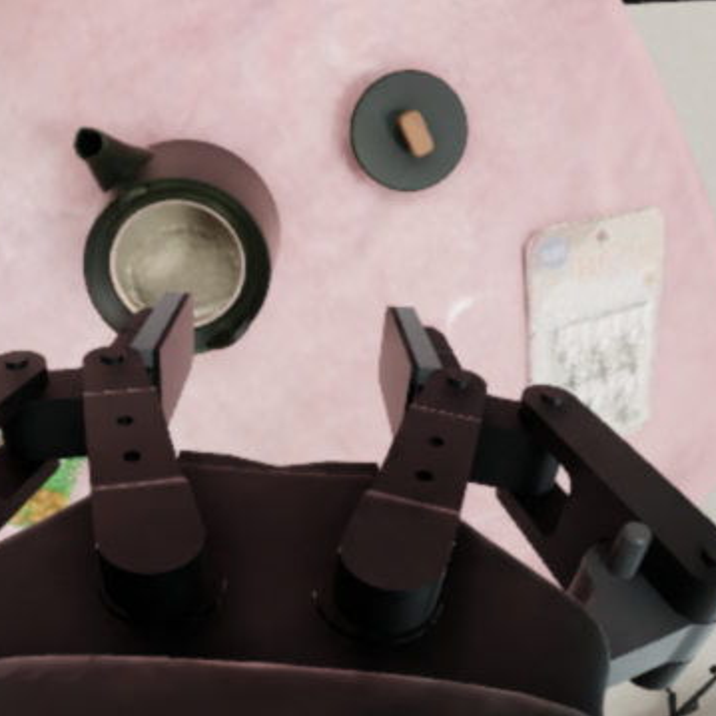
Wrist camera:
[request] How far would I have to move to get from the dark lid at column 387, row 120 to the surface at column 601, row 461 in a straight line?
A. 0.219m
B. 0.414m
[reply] A.
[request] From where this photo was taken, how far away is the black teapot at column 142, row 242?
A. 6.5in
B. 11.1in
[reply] B.
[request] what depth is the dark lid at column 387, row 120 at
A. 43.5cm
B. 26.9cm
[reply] B.
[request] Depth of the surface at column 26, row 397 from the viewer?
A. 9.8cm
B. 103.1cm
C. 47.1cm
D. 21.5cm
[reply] A.
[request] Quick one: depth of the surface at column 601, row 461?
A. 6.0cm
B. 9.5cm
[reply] B.
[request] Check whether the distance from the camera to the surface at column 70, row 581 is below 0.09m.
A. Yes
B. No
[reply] A.
